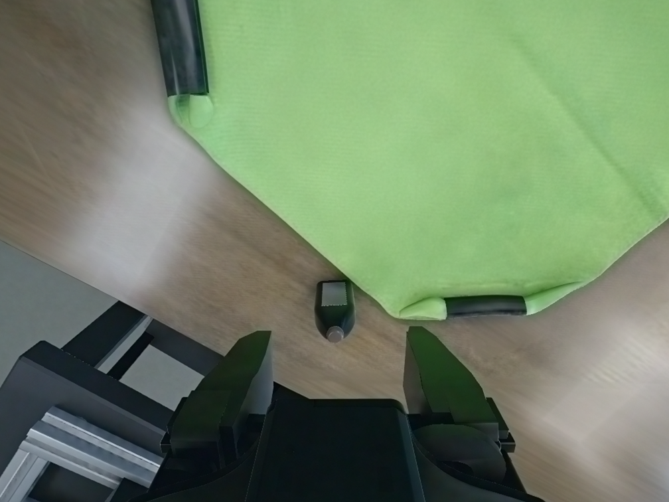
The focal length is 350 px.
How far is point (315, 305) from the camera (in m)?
0.183
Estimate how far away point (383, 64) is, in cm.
17.2
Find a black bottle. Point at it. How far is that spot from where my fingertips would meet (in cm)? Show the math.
Where the fingertips would meet: at (338, 349), depth ~ 14.2 cm
Black bottle: at (341, 305), depth ~ 17.9 cm
Ahead = object depth - fingertip depth = 17.9 - 14.2 = 3.7 cm
Right of the fingertips ~ 0.2 cm
Down from the fingertips ~ -1.0 cm
Total distance = sqrt(ahead**2 + right**2 + down**2) = sqrt(3.7**2 + 0.2**2 + (-1.0)**2) = 3.8 cm
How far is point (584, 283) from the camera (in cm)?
20.6
